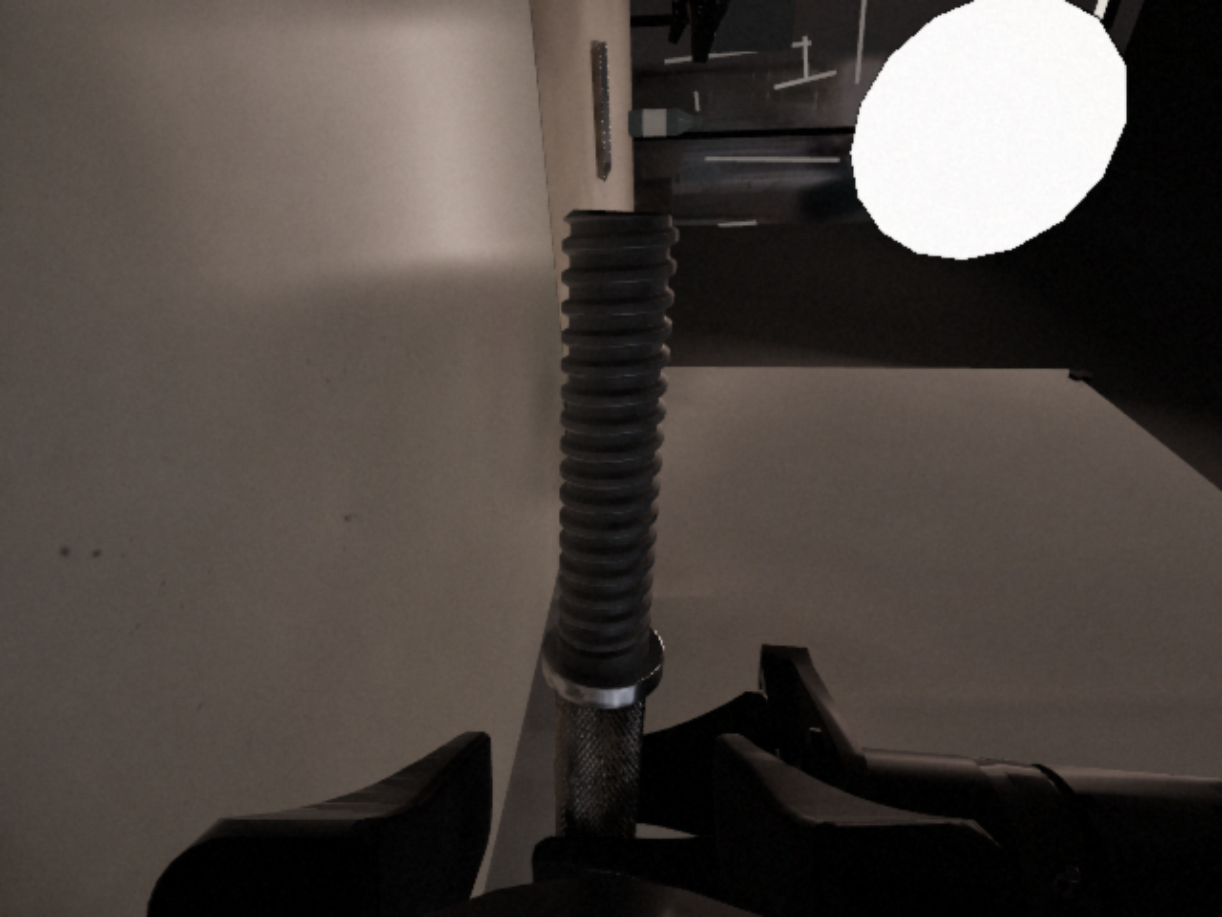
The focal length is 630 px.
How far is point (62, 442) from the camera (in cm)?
17.3
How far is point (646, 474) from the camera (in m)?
0.142
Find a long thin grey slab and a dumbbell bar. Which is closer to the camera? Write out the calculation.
Long thin grey slab: pixel (602, 65), depth ~ 124.5 cm
Dumbbell bar: pixel (596, 702), depth ~ 15.6 cm
Compare the depths: 15.6 < 124.5
Closer: dumbbell bar
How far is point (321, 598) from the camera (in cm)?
30.2
